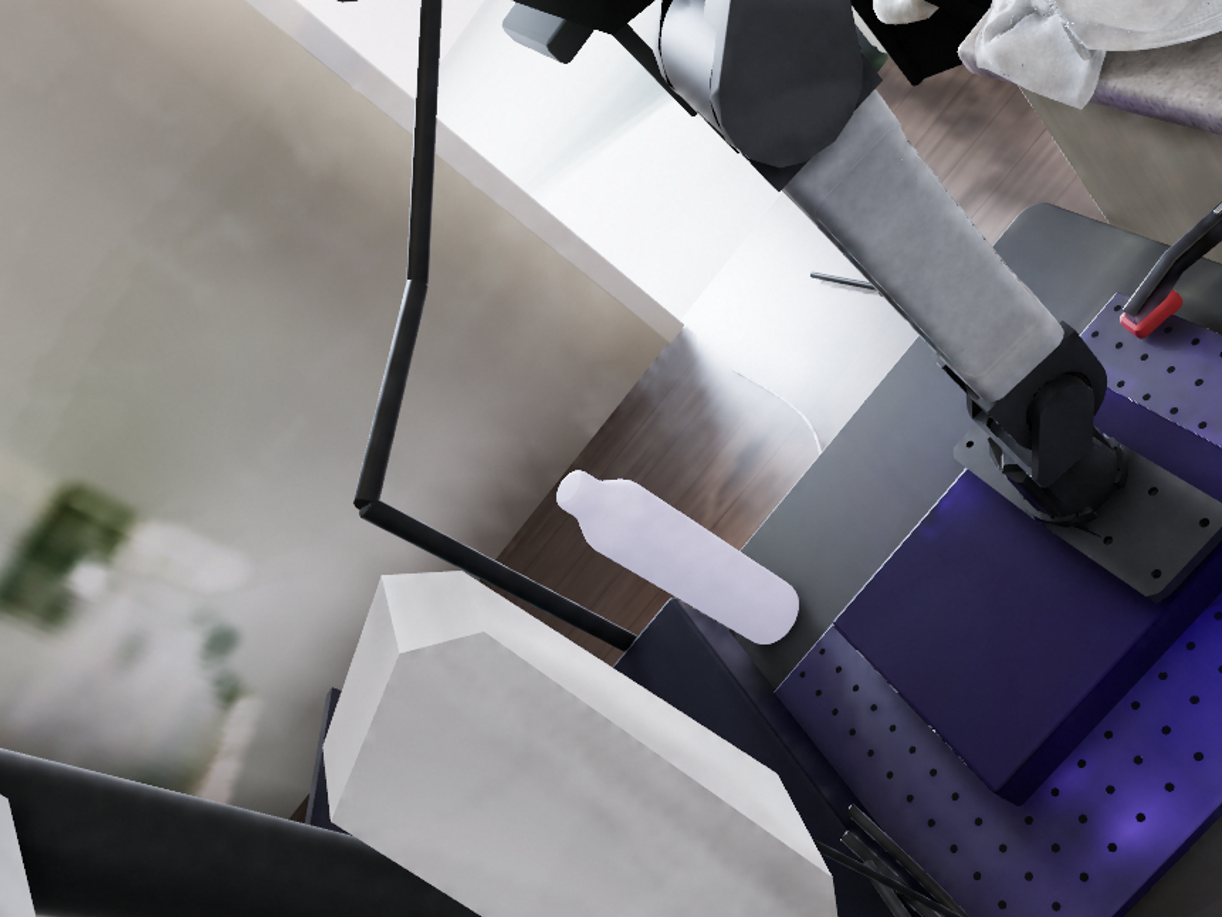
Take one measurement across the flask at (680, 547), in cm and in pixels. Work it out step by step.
Real size ≈ 5.8 cm
Endpoints: (658, 586), (695, 522)
Apparent size = √((695 - 658)² + (586 - 522)²) = 74 px
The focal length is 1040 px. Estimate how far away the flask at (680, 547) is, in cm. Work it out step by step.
Distance = focal length · real size / apparent size = 1040 · 5.8 / 74 = 81.5 cm
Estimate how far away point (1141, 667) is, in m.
0.66
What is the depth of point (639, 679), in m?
0.89
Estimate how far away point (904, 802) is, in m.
0.74
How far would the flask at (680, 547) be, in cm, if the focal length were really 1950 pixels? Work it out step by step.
Distance = focal length · real size / apparent size = 1950 · 5.8 / 74 = 152.8 cm
